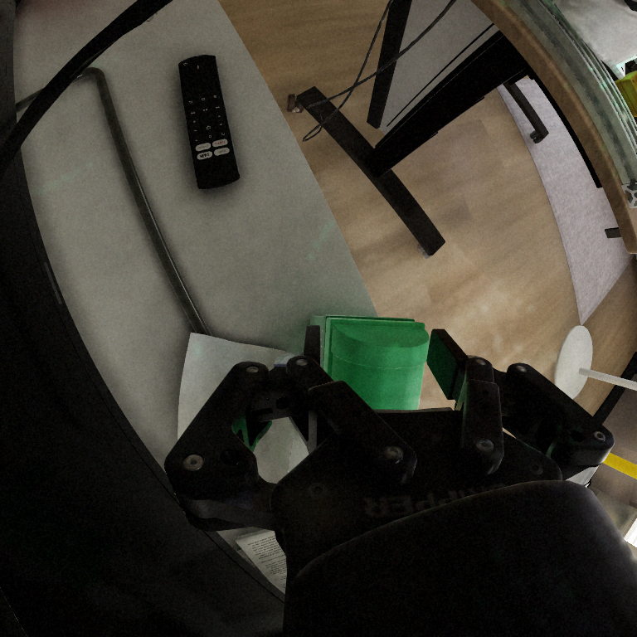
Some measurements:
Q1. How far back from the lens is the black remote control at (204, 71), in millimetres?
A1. 228 mm

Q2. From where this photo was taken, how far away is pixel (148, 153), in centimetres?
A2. 24.4 cm

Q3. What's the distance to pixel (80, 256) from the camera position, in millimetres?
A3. 239 mm

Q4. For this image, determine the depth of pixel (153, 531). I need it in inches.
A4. 6.9 in

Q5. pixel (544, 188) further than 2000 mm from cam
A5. No

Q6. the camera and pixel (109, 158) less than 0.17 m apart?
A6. No

